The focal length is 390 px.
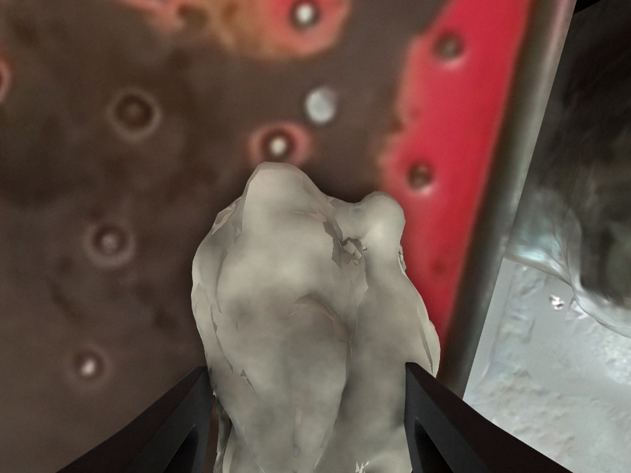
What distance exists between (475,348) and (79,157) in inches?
5.43

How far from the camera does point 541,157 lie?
14.46 inches

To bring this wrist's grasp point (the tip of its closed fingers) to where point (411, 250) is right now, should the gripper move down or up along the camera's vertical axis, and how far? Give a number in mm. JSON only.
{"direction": "up", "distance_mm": 36}

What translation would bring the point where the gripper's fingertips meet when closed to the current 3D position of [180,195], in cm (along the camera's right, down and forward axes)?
(-4.0, -5.3, 1.4)

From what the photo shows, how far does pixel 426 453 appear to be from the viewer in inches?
3.64

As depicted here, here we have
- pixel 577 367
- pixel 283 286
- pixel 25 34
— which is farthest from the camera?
pixel 577 367

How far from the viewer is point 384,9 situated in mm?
120

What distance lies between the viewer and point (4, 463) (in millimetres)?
128

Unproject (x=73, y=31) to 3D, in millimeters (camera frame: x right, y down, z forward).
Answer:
(-74, -63, 119)

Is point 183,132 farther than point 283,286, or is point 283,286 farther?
point 183,132

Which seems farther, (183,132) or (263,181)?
(183,132)

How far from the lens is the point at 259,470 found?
0.102 metres

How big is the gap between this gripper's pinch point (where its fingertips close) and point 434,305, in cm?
4.8

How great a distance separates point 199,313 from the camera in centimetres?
10.4

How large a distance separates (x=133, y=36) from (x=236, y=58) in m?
0.032

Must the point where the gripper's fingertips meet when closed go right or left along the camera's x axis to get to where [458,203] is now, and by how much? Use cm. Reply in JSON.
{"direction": "right", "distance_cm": 4.8}

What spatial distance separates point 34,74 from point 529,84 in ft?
0.496

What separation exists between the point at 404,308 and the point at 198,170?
0.075 meters

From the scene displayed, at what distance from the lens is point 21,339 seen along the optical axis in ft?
0.412

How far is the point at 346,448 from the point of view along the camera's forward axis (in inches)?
4.09

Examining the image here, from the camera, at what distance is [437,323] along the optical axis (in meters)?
0.126

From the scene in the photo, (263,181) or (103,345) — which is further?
(103,345)

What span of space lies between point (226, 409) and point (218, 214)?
52mm

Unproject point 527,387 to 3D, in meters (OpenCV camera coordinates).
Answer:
(0.542, 0.387, 0.995)

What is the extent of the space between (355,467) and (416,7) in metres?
0.135

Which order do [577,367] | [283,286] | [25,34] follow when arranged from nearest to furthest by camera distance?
[283,286], [25,34], [577,367]

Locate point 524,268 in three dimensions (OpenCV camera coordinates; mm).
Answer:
(522, 81, 972)
